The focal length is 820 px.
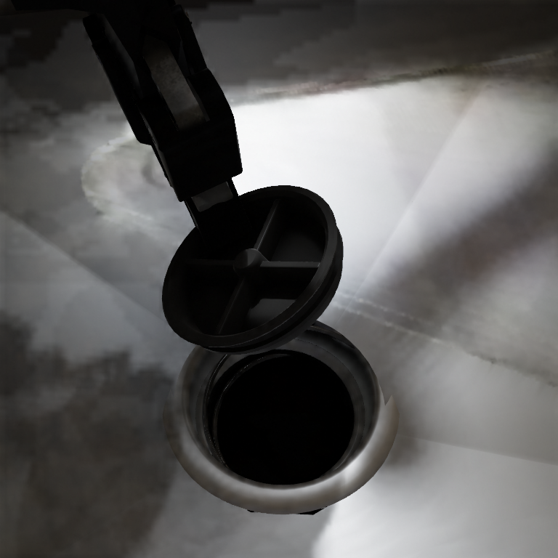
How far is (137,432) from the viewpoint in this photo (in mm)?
378

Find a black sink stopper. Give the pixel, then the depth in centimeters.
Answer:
(243, 305), 33.0 centimeters

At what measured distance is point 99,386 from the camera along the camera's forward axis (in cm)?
38.7

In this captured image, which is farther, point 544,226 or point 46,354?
point 544,226

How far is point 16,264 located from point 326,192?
167 mm

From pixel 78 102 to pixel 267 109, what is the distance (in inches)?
4.22

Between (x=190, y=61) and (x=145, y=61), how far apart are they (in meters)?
0.033

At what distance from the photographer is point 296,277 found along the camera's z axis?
32.9cm

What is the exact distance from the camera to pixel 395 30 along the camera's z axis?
500 millimetres

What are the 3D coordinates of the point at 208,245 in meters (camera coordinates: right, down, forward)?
(-0.031, -0.015, 0.358)

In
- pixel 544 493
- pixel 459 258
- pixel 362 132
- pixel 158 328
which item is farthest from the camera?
pixel 362 132

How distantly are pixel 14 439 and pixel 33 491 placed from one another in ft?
0.086

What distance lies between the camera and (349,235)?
435 mm

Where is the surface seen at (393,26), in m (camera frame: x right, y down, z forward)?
(0.070, -0.155, 0.501)

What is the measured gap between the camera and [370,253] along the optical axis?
431 millimetres

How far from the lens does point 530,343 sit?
16.13 inches

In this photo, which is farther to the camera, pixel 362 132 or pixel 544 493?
pixel 362 132

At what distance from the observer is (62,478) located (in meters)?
0.365
